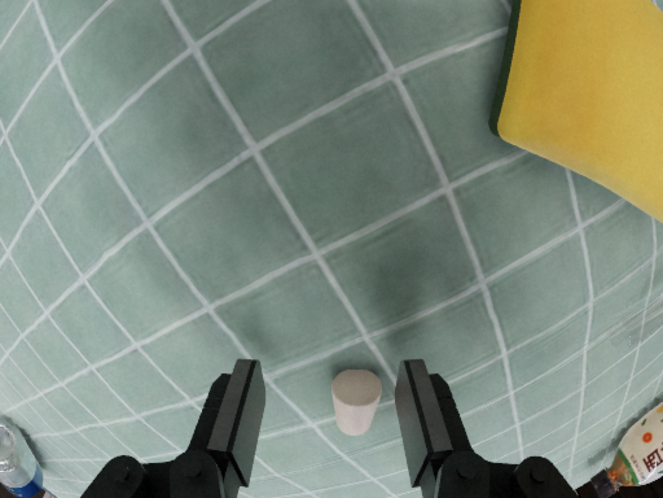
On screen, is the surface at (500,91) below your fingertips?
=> No
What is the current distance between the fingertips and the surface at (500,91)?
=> Roughly 0.11m
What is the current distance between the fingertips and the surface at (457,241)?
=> Roughly 0.06m
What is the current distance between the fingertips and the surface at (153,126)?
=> Roughly 0.10m
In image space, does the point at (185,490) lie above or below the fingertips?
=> Below
